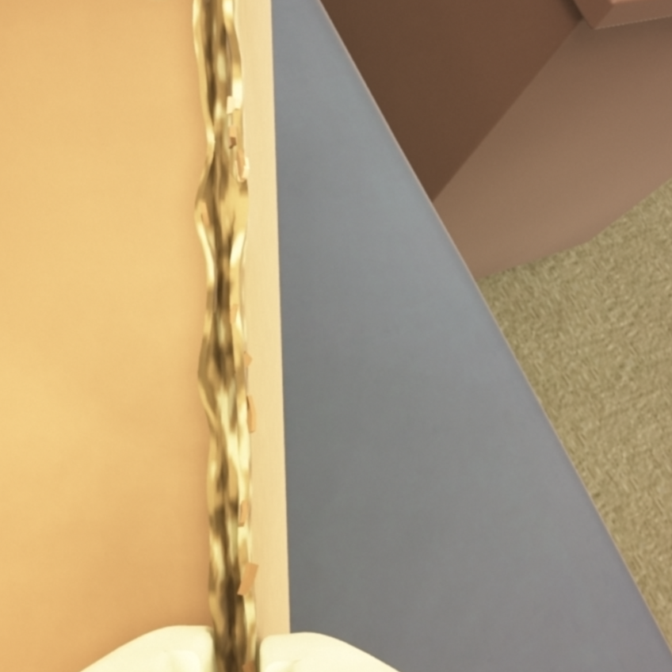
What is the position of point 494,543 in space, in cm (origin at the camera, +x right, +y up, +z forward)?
(5.2, -6.9, 24.4)

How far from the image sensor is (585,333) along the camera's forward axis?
4.007ft

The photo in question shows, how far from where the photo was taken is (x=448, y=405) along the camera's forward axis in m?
0.257

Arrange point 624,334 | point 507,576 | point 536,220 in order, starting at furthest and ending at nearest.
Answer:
point 624,334 → point 536,220 → point 507,576

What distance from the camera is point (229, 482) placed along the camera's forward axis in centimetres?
6.2

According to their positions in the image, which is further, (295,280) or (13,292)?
(295,280)

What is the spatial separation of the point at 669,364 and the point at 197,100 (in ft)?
4.277

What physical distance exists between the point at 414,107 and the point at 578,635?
0.539m

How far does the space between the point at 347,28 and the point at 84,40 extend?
0.708 m

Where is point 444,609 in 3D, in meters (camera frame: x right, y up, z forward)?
(0.034, -0.086, 0.231)

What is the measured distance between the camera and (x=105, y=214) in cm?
9.1

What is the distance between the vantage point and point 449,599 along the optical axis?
0.233m

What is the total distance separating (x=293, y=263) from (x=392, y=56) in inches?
19.49

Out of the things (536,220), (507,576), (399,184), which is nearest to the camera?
(507,576)

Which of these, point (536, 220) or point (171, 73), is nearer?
point (171, 73)

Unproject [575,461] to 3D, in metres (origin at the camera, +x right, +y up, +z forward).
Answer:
(0.367, -0.192, 1.128)

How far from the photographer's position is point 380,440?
0.804 feet

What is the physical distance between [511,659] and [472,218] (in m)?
0.630

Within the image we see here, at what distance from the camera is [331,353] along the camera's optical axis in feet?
0.823

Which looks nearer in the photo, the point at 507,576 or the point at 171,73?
the point at 171,73

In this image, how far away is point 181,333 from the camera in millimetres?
91

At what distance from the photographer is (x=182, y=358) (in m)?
0.091

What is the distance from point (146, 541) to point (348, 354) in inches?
6.44
